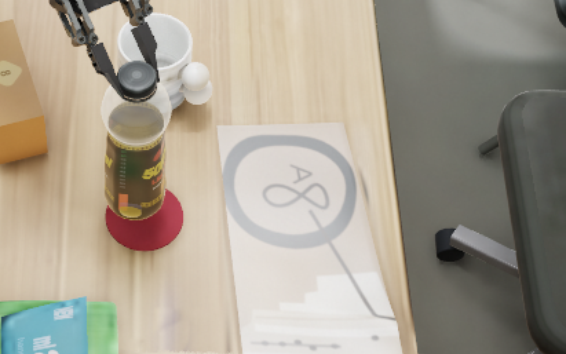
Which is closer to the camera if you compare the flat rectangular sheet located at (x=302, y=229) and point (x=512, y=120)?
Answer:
The flat rectangular sheet located at (x=302, y=229) is nearer the lens.
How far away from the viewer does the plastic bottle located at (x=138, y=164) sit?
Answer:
Maybe 1.21 metres.
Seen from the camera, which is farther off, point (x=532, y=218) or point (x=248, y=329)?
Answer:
Point (x=532, y=218) is further.
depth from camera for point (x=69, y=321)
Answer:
About 1.24 metres.
